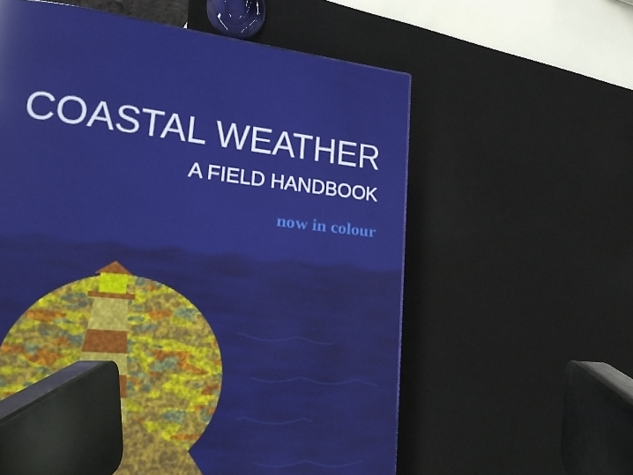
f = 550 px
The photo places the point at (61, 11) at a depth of 23.0cm.
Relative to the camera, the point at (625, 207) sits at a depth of 31.8cm.
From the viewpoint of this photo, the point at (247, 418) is 21.2cm away.
